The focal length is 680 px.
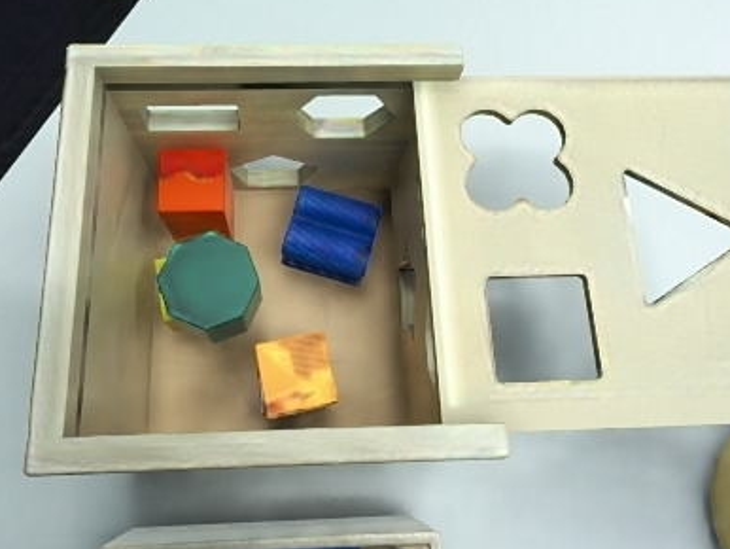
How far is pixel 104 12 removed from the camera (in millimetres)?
1178

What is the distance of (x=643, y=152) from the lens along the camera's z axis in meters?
0.247

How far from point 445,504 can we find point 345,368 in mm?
80

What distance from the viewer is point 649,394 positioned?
0.747ft

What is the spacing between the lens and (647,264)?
37.9cm

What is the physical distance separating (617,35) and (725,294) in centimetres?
23.4

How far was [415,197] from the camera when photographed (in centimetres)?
28.8

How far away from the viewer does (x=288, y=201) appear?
34.7cm

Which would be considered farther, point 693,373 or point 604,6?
point 604,6

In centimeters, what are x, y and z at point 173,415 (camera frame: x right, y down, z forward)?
(-9.0, 6.4, 31.8)

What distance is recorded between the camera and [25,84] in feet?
3.709

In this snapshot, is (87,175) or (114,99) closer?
(87,175)

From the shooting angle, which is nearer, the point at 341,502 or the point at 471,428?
the point at 471,428

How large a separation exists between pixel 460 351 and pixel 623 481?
0.577 feet

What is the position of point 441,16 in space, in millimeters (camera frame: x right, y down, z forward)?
(47, -159, 402)

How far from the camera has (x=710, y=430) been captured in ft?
1.189

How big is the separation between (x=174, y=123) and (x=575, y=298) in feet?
0.743

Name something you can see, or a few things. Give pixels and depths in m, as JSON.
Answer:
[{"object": "blue clover block", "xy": [335, 228], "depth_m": 0.313}, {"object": "green octagonal block", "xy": [212, 262], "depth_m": 0.266}, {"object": "wooden shape sorter cube", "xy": [174, 400], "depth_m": 0.319}, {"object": "orange cube", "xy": [309, 377], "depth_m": 0.272}]
